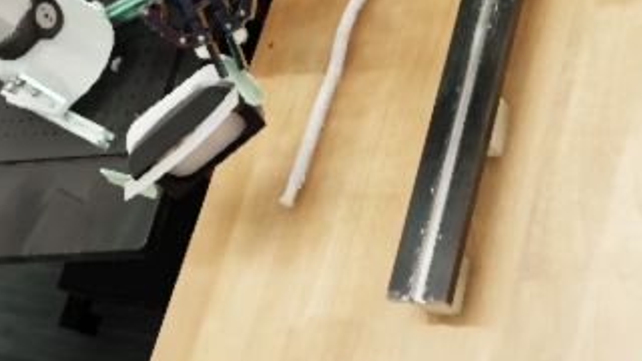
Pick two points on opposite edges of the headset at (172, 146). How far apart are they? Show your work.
True span ≈ 18.3 cm
Endpoints: (124, 186), (254, 79)
Apparent span = √((254 - 124)² + (186 - 79)²) = 168 px
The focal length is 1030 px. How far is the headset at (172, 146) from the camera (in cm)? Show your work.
Distance from the camera = focal length × true span / apparent span = 1030 × 18.3 / 168 = 112.2 cm
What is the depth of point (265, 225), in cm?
122.8
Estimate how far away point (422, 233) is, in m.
1.006
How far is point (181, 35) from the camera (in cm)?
103.5
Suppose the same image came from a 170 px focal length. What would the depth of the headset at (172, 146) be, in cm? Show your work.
Distance from the camera = focal length × true span / apparent span = 170 × 18.3 / 168 = 18.5 cm
